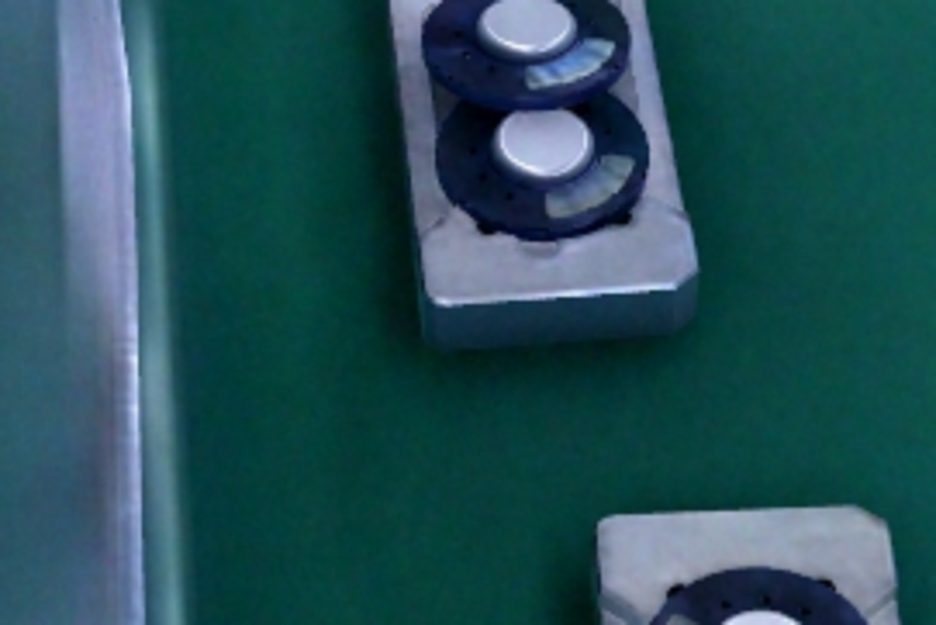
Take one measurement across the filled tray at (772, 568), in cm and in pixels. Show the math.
True size ≈ 4.8 cm
Opposite edges: (590, 568), (893, 568)
Apparent size = 893 − 590 = 303 px
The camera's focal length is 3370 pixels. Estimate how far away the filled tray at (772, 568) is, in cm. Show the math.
Distance from the camera = focal length × true size / apparent size = 3370 × 4.8 / 303 = 53.4 cm
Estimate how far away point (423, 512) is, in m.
0.551
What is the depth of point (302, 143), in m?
0.606
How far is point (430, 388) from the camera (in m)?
0.569
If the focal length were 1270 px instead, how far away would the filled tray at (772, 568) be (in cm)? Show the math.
Distance from the camera = focal length × true size / apparent size = 1270 × 4.8 / 303 = 20.1 cm
